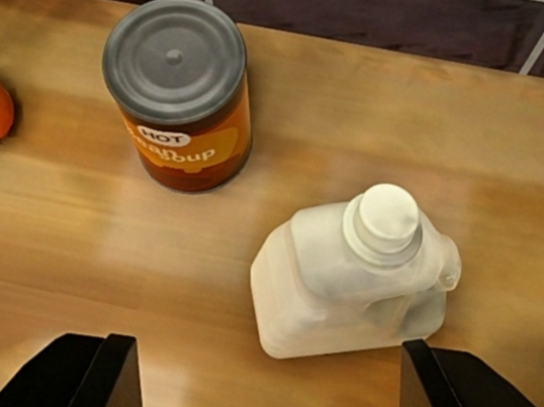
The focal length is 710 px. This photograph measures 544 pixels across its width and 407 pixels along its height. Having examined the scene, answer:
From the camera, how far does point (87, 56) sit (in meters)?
0.28

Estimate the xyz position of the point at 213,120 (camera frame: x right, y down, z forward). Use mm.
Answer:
(-18, -25, 214)

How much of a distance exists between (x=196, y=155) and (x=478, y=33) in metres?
0.12

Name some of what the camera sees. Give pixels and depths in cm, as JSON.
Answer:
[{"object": "white bottle", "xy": [307, 287], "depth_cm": 18.1}]

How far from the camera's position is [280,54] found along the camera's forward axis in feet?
0.93

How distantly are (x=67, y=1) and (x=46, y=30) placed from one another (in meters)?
0.02

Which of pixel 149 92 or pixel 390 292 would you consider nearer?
pixel 390 292

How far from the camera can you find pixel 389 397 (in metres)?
0.24

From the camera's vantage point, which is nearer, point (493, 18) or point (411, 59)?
point (493, 18)

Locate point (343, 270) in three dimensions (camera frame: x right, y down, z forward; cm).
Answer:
(1.8, 1.7, 17.6)

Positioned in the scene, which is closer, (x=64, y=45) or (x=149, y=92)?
(x=149, y=92)

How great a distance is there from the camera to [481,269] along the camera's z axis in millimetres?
253

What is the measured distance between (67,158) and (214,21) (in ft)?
0.29

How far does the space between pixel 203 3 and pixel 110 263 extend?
98 millimetres

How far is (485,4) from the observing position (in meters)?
0.25

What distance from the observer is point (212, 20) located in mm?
218

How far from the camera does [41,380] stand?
0.11 m

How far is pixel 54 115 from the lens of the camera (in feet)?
0.90
